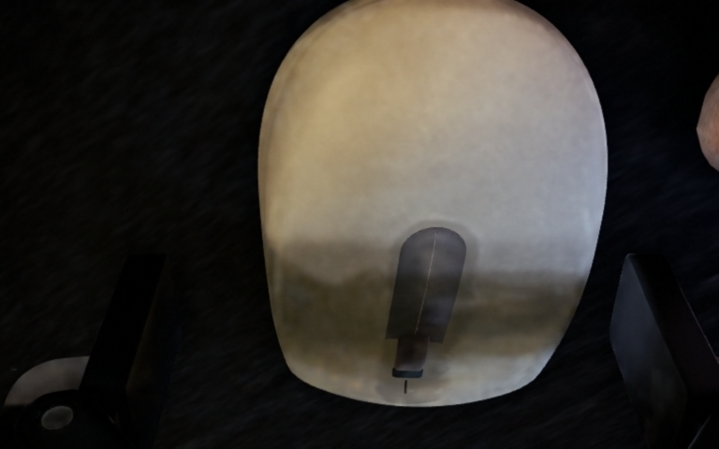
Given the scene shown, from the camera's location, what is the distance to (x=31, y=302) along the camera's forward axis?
186 mm

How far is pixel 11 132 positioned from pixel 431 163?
87 mm

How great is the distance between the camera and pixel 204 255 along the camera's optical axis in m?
0.179

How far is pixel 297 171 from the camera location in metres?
0.133

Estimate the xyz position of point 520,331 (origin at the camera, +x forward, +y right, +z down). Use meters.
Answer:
(0.152, 0.030, 0.020)

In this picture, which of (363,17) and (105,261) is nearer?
(363,17)

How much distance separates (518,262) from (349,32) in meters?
0.047

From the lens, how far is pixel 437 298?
142mm

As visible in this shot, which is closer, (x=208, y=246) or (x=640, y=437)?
(x=208, y=246)

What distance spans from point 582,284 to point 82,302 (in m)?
0.109

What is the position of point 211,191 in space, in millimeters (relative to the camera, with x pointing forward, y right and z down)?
(170, -30, -7)

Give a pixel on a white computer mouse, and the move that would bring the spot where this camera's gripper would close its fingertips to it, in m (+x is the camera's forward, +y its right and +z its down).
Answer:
(491, 225), offset (-0.039, 0.014, -0.006)

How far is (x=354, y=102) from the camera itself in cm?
12.8

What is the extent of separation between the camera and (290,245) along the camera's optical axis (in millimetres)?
141

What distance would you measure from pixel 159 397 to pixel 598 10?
0.344 ft

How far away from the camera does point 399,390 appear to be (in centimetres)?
16.9

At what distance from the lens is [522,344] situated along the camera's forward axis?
0.512 feet
